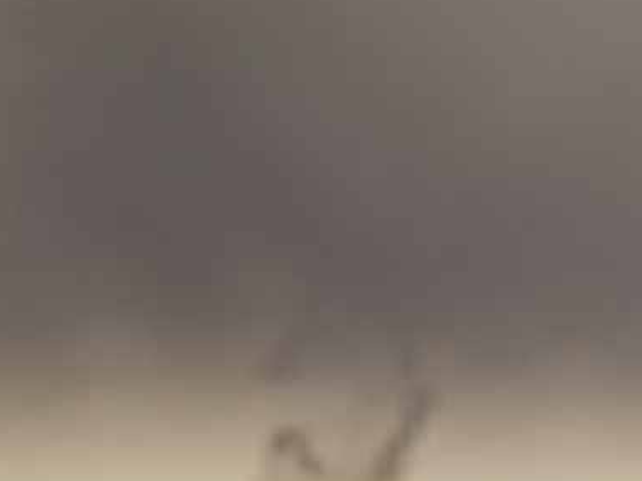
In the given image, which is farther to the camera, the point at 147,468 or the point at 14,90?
the point at 147,468

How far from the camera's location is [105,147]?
71.6 centimetres

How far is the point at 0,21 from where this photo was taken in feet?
2.28

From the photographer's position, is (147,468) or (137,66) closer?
(137,66)

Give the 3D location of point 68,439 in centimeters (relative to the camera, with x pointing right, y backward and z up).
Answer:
(-4.9, -77.6, -3.9)

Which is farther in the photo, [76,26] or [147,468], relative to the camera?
[147,468]

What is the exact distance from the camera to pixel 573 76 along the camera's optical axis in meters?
0.70

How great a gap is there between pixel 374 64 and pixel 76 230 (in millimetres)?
71

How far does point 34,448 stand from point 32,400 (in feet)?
0.05

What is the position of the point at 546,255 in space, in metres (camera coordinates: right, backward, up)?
(0.041, -0.729, -0.003)

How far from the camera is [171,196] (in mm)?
724

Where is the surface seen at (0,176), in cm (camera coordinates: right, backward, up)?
(-5.8, -72.3, 1.2)

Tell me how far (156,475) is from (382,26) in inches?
5.15

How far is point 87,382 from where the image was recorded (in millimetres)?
763

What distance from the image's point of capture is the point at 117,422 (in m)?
0.77

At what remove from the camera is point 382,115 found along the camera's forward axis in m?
0.71

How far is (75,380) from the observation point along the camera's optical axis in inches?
30.04

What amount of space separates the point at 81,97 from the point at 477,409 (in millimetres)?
107

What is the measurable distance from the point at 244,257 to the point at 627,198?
72 millimetres

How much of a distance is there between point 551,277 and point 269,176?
57 millimetres

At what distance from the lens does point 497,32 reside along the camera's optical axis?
690 mm
